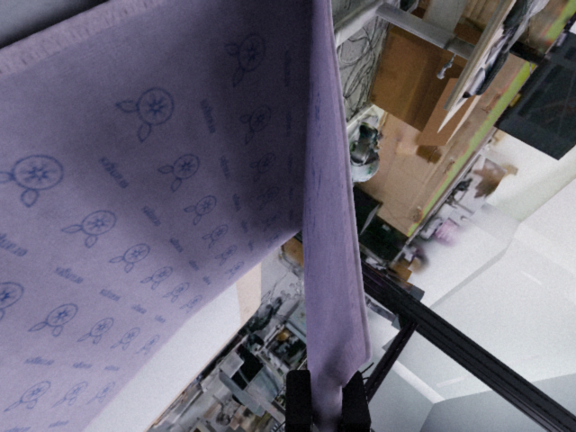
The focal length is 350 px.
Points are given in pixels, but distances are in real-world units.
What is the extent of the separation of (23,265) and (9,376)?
0.321ft

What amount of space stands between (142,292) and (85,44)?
0.214 m

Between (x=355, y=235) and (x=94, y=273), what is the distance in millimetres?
210

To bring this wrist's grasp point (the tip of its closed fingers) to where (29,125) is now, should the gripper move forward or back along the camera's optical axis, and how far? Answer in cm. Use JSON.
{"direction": "forward", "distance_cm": 2.0}

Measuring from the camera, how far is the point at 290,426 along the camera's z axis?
99 millimetres

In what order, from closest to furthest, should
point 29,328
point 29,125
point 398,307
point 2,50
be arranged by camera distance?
point 2,50, point 29,125, point 29,328, point 398,307

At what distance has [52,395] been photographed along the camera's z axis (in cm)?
28.0

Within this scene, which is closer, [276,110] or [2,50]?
[2,50]

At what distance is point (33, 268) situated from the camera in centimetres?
19.0

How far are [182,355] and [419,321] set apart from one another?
42.30 inches

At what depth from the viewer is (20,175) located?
0.151 m

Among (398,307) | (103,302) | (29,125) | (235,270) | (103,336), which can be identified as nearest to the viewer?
(29,125)

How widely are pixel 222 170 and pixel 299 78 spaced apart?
0.269 feet

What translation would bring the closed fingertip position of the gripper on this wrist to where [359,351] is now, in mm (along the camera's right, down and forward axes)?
(4, -28, -40)

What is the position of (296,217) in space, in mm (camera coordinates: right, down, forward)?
(11, 2, 421)

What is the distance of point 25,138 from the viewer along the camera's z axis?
141 millimetres

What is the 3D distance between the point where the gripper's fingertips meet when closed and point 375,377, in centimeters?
125.2

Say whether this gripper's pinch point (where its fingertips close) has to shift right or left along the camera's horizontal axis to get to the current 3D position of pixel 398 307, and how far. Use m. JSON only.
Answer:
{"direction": "right", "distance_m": 0.421}

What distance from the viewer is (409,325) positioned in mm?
1328

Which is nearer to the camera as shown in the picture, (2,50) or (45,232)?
(2,50)

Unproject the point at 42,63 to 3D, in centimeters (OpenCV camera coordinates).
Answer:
(-8.9, -5.5, 12.7)

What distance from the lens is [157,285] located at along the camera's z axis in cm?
30.4

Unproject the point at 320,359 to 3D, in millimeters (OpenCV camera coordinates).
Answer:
(10, 42, 101)

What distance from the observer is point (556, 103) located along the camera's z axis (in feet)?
4.408

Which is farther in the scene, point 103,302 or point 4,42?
point 103,302

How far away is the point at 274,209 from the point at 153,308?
5.88 inches

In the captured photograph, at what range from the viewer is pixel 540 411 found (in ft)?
3.870
